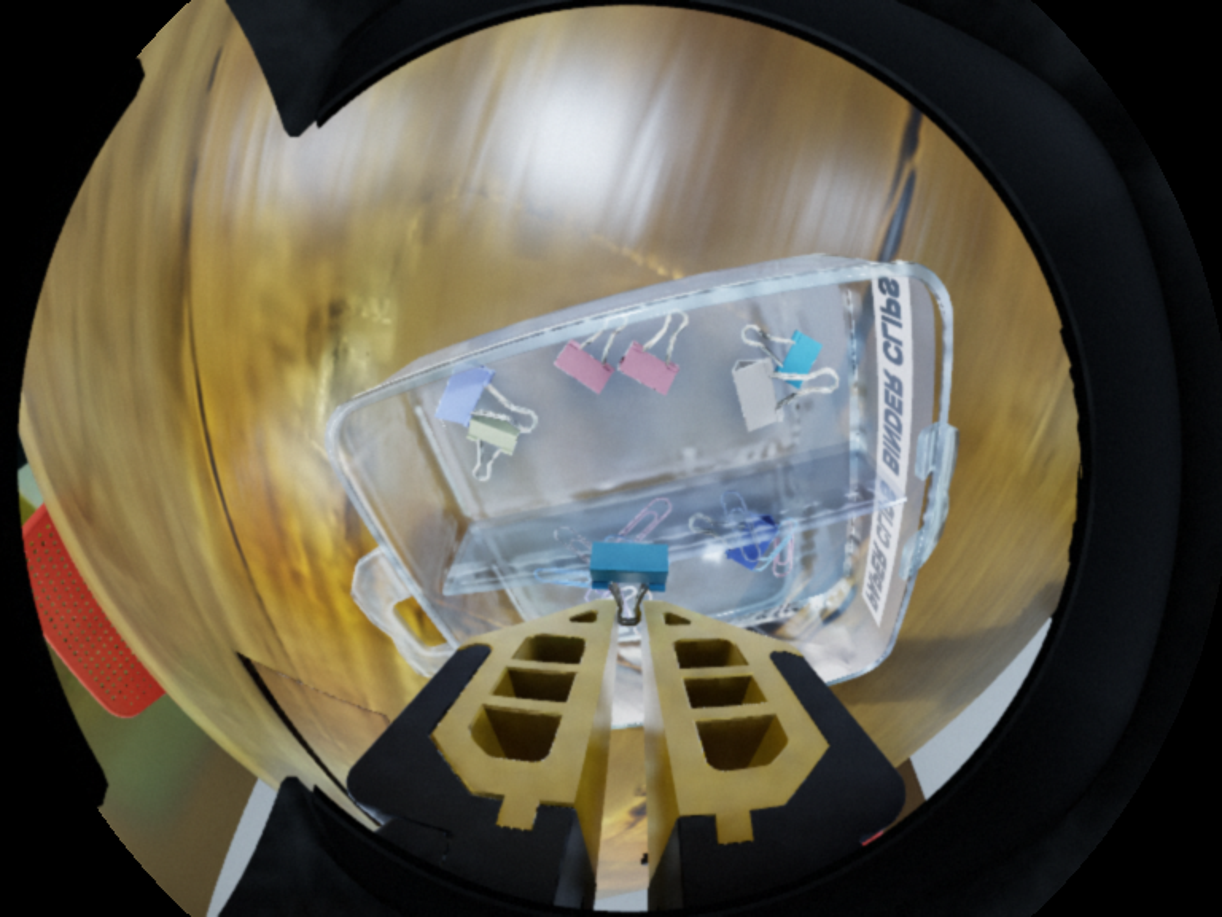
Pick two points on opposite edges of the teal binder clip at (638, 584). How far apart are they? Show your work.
Real size ≈ 1.5 cm
Edges: (592, 583), (664, 586)
Size in the image = sqrt((664 - 592)^2 + (586 - 583)^2) = 72 px
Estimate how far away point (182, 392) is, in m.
0.12
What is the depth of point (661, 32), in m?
0.08
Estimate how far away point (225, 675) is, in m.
0.25
